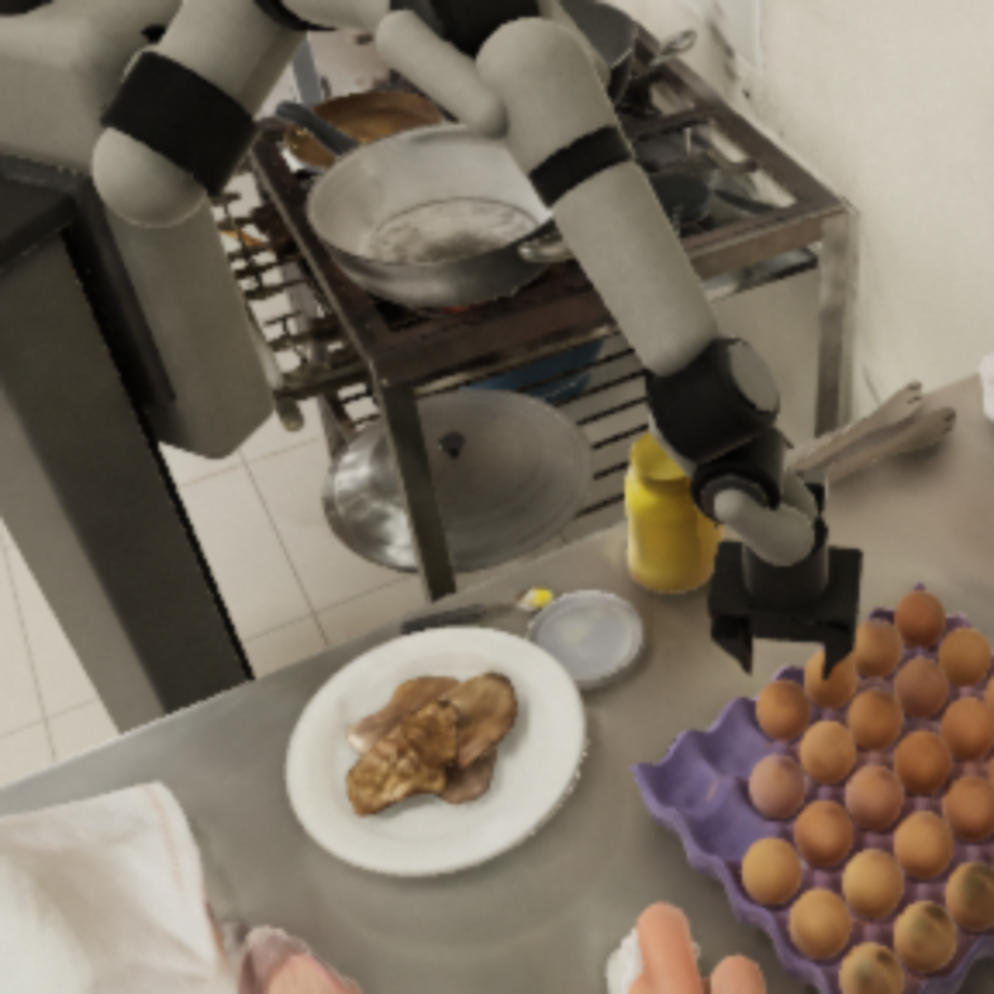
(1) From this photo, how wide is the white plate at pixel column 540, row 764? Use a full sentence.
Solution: For the white plate at pixel column 540, row 764, the width is 0.2 m.
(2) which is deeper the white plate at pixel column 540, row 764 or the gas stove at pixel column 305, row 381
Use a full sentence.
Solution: Of the two, the white plate at pixel column 540, row 764 and the gas stove at pixel column 305, row 381, the farther is the gas stove.
